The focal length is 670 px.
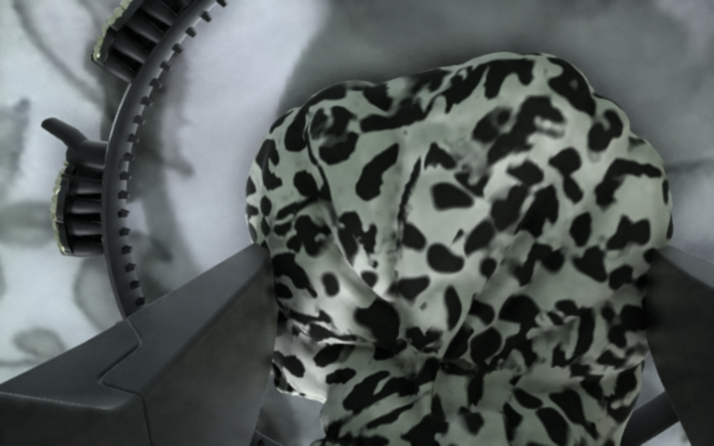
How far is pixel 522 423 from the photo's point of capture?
0.322 feet

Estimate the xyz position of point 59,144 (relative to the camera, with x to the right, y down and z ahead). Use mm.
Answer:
(-56, -15, 126)

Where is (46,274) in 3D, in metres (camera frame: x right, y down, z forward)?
(-0.062, 0.010, 0.135)

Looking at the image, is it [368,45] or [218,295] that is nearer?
[218,295]

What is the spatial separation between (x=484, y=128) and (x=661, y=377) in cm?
4.6

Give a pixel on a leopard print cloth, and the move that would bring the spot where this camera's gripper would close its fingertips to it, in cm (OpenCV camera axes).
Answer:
[521,205], offset (0.9, -1.1, -1.6)

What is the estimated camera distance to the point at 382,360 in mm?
99

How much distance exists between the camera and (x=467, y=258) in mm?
94

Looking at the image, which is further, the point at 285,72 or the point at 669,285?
the point at 285,72

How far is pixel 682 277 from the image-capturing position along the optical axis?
94 mm

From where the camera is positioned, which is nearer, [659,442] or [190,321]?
[190,321]

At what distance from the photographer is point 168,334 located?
7.5 centimetres

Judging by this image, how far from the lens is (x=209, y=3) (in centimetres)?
10.5

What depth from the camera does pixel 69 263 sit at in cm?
13.4

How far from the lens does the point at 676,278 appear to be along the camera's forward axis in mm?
96

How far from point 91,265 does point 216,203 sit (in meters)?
0.029

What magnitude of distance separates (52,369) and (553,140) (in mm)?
71
